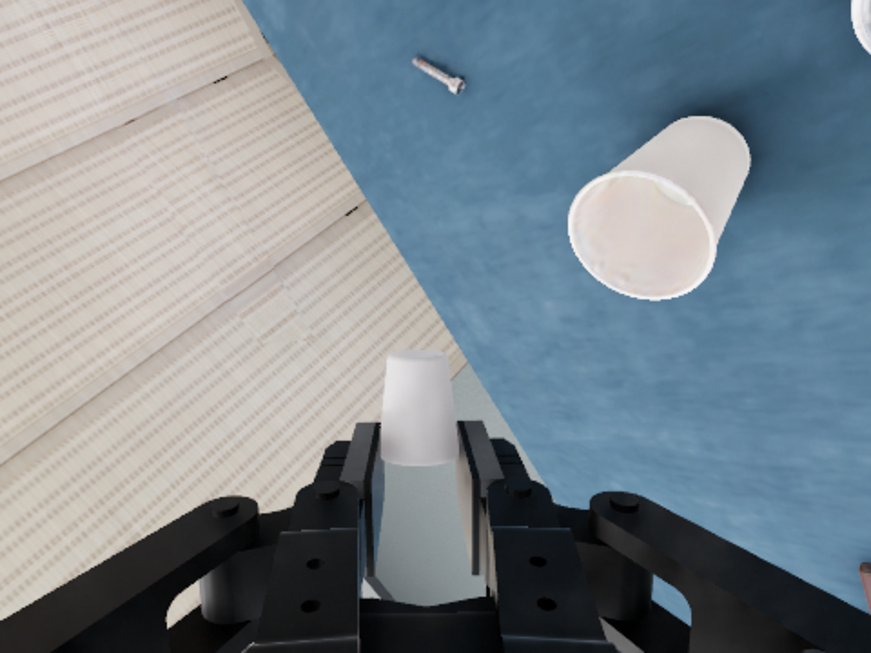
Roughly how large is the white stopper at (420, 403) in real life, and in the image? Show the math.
Actual size ~ 2.8 cm
Edges: (420, 350), (420, 466)
Apparent size = 466 - 350 = 116 px
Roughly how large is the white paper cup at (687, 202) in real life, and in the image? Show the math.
Actual size ~ 10.1 cm
Edges: (589, 272), (749, 159)
Apparent size = sqrt((749 - 589)**2 + (272 - 159)**2) = 196 px
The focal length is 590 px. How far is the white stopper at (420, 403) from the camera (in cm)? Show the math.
Depth = focal length * actual size / apparent size = 590 * 2.8 / 116 = 14.2 cm
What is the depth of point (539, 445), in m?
0.638
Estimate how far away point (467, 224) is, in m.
0.499
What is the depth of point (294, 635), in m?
0.070
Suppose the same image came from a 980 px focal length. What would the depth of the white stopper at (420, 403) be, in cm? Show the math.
Depth = focal length * actual size / apparent size = 980 * 2.8 / 116 = 23.7 cm
